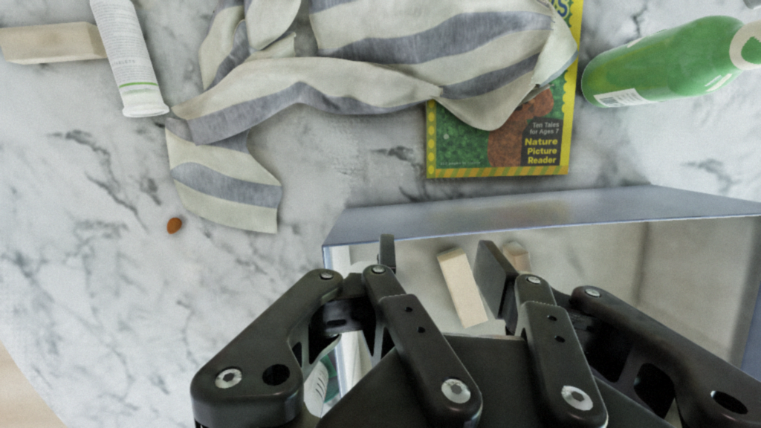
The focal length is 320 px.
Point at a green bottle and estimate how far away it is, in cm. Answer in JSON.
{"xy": [704, 62], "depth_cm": 19.1}
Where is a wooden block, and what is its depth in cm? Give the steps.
Position in the image: (474, 313)
Edges: (450, 251), (476, 324)
Span in pixels = sqrt((476 - 450)^2 + (324 - 251)^2) = 77 px
Physical span: about 7.7 cm
Depth = focal length * physical span / span in pixels = 320 * 7.7 / 77 = 32.0 cm
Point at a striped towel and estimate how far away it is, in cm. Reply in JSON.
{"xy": [481, 70], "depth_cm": 26.1}
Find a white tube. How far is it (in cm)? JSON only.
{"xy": [133, 49], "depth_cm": 26.0}
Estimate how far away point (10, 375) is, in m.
1.223
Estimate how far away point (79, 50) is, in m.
0.269
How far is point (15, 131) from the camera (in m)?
0.298
